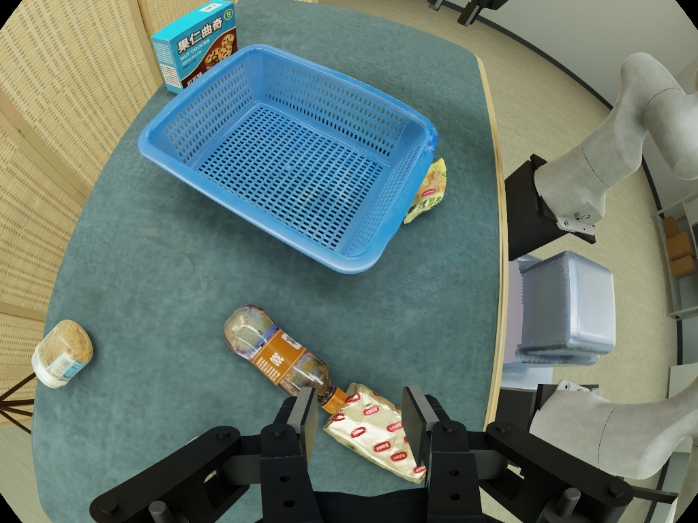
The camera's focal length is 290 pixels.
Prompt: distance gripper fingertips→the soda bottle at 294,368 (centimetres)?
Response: The gap from the gripper tips to the soda bottle at 294,368 is around 18 centimetres.

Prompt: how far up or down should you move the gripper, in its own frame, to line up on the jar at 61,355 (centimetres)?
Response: In the gripper frame, the vertical correction needed to align with the jar at 61,355 is 5 centimetres down.

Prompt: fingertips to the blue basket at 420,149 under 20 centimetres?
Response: Nope.

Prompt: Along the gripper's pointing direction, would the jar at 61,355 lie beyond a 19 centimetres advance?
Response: Nope.

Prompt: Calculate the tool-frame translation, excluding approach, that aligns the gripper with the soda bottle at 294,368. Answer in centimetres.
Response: Aligning the claw with the soda bottle at 294,368 in the gripper frame takes 6 centimetres to the left and 4 centimetres down.

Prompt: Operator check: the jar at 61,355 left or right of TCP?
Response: The side of the gripper that the jar at 61,355 is on is the left.

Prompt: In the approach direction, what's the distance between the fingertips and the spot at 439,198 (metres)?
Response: Counting only the direction the gripper points, the spot at 439,198 is ahead of the jaw tips by 0.28 metres.

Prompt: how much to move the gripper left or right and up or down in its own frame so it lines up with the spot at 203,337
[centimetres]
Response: In the gripper frame, pointing the fingers straight at the spot at 203,337 calls for a shift of 19 centimetres to the left and 3 centimetres down.

